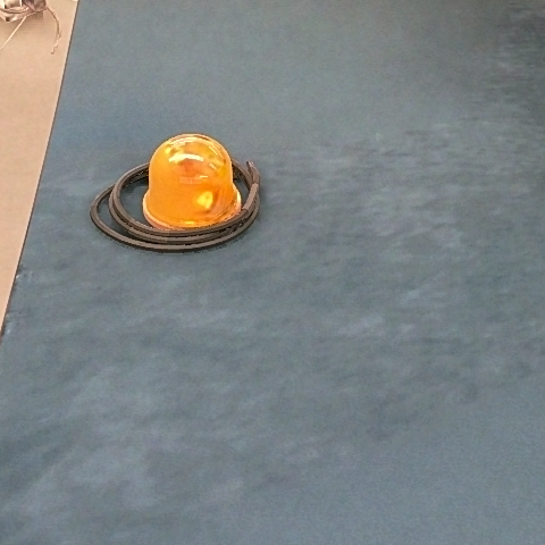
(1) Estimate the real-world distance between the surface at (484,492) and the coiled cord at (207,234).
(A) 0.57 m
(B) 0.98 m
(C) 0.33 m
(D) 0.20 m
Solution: C
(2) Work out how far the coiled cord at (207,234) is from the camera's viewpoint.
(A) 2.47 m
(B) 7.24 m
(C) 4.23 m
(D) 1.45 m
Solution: D
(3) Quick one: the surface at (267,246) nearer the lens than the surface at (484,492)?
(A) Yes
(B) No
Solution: B
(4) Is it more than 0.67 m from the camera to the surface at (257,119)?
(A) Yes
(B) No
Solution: A
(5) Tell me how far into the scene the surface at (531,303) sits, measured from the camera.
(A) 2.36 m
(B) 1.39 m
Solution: B
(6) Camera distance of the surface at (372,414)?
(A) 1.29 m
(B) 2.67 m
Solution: A
